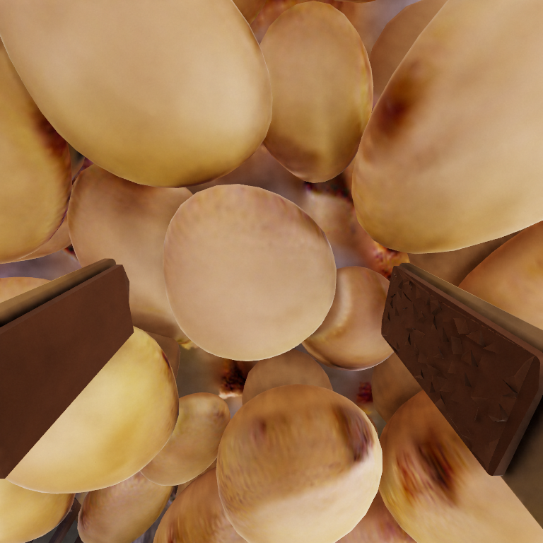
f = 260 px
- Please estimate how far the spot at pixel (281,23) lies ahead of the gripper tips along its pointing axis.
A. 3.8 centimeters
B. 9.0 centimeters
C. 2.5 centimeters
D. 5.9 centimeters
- C
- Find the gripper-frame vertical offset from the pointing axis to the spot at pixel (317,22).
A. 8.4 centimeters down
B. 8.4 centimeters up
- B
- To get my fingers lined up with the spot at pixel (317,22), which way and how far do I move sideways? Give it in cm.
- 1.9 centimeters right
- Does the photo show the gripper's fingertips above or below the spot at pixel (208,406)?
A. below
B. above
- B
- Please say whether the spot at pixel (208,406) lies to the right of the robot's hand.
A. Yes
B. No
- B
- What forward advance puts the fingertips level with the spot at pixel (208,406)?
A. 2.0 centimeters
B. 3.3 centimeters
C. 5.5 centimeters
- B
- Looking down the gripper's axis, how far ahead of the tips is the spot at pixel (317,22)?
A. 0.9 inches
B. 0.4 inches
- A
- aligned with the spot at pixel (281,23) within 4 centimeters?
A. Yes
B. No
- B
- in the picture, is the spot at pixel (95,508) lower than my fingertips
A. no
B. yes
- B
